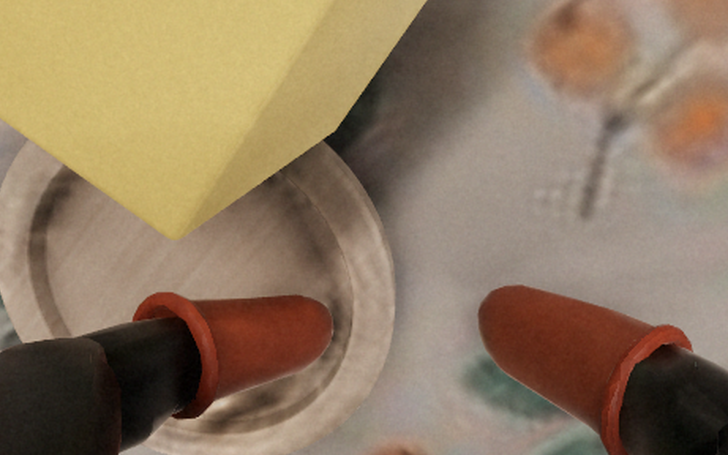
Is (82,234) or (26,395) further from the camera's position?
(82,234)

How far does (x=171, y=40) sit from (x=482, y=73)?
0.076m

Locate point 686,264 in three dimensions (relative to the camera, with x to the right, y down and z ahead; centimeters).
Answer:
(7.7, 0.9, 11.0)

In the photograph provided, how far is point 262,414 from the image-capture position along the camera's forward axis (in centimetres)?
14.2

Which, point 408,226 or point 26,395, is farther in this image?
point 408,226

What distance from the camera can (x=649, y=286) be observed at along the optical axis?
0.374ft

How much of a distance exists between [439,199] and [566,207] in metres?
0.030

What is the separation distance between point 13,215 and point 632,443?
0.460ft

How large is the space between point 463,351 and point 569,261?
0.120 feet

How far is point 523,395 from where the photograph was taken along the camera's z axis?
131 millimetres

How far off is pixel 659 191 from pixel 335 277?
3.10 inches

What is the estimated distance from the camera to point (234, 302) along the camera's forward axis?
9.2 centimetres

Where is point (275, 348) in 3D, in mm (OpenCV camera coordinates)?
(-15, 21, 90)

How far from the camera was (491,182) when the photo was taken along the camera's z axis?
11.2 cm

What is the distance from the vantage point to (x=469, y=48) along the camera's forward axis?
0.334 feet

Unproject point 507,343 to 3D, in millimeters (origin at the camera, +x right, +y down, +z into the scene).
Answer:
(28, 22, 92)

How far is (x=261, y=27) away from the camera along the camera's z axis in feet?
0.137

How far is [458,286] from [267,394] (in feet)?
0.199

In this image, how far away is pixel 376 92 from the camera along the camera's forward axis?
109mm

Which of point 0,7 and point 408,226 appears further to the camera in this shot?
point 408,226

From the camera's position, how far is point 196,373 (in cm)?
8.1
